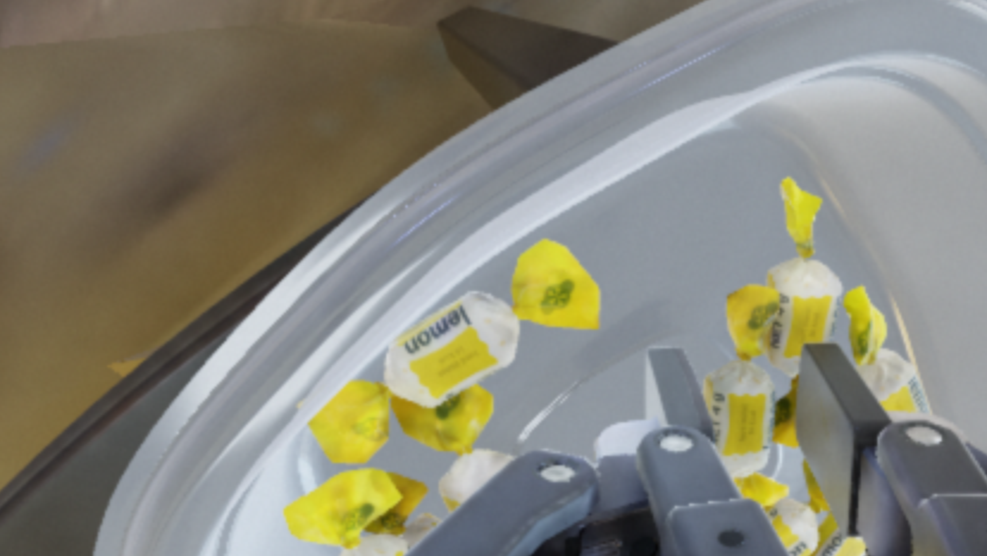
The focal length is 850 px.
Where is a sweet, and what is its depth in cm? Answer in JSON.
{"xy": [544, 273], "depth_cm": 15.7}
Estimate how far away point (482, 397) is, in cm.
16.7
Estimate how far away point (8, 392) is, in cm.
85.3
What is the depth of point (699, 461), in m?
0.12
